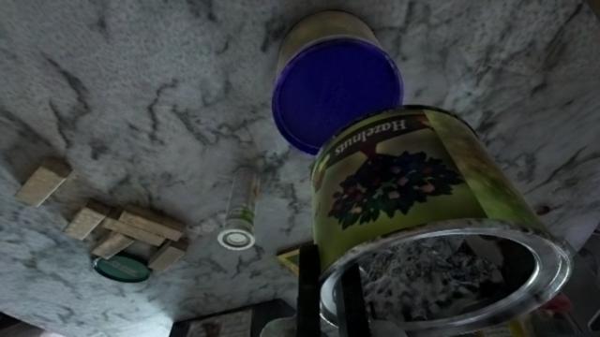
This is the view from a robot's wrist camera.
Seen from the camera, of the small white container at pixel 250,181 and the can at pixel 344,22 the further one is the small white container.
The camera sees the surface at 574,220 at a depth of 0.391 meters.
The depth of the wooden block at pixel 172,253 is 0.407 meters.
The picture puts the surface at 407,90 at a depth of 0.260 meters.
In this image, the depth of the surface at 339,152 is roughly 0.122 meters.
